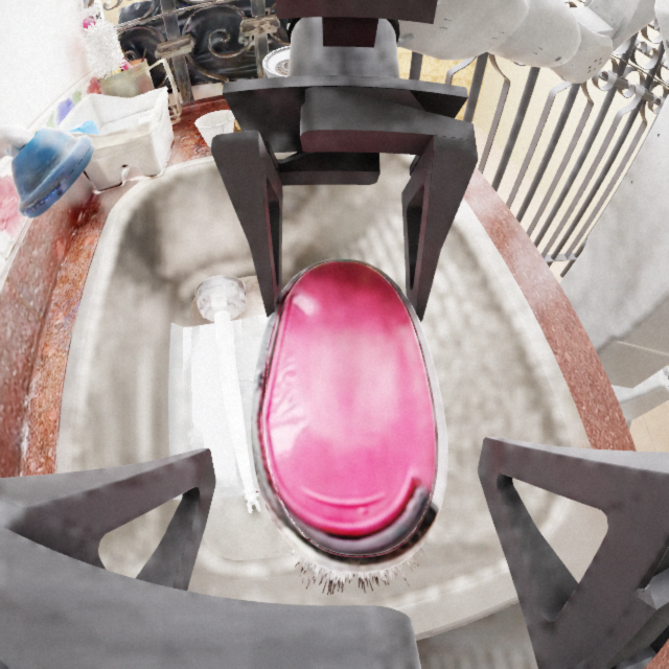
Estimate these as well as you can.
is the gripper right of point (392,299)
Write 1 for yes and 0 for no.
0

Robot: what's my move to point (116,322) in my own frame, on all axes, in inches? Number only. Use signs: + is right and up and forward.
[-10.0, 0.2, 9.6]

What's the depth to point (392,299), in inches? Number only.
5.7

Tell me the sideways offset of point (464,99) relative to the end effector. Use inches. Number only. Count right as positive.
2.0

How far must you still advance to be level with point (464,99), in inches? Number only.
1.5

End effector frame, image vertical: up or down toward point (464,99)?
up

